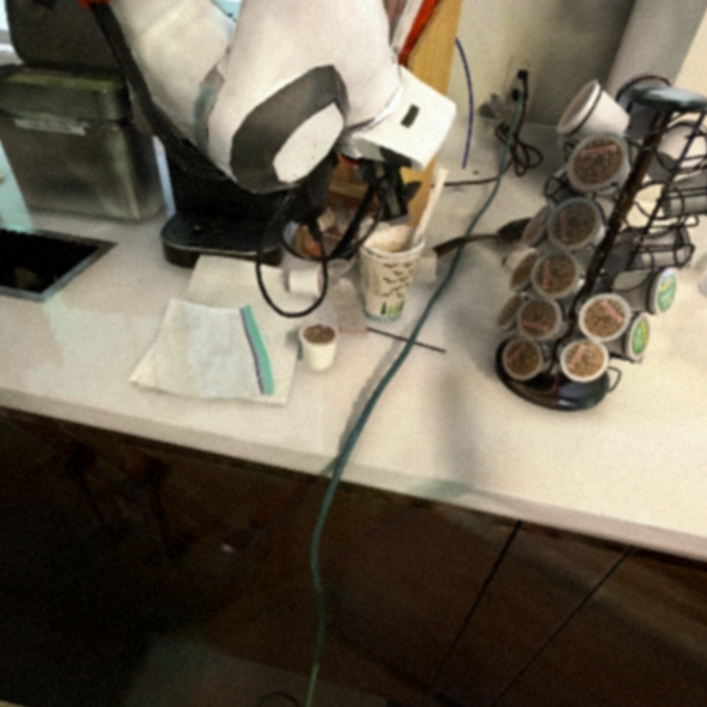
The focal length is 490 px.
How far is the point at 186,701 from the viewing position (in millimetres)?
1064

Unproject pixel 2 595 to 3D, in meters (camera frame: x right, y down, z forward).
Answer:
(-0.871, 0.601, 1.207)

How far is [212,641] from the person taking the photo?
1021mm

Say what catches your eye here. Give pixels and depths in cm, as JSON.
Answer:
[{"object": "cupboard door", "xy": [673, 634], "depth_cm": 61.9}, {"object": "patterned paper cup", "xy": [388, 301], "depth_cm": 67.8}, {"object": "zip bag", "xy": [210, 345], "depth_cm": 62.9}]

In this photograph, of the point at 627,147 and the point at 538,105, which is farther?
the point at 538,105

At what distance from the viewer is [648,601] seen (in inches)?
23.01

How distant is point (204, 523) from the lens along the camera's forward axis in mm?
699

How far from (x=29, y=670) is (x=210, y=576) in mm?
657

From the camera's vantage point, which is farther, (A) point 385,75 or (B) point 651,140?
(B) point 651,140

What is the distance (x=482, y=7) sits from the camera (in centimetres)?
109.3

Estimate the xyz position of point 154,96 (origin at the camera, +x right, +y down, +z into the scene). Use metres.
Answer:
(-0.161, -0.208, 0.397)

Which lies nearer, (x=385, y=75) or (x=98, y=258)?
(x=385, y=75)

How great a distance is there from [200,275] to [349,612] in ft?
1.918

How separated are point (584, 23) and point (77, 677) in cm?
183.6

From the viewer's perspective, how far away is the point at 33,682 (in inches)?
42.27

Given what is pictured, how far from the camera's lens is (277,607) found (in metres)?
0.833

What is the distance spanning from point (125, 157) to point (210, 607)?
0.812m

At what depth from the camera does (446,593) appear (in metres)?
0.676
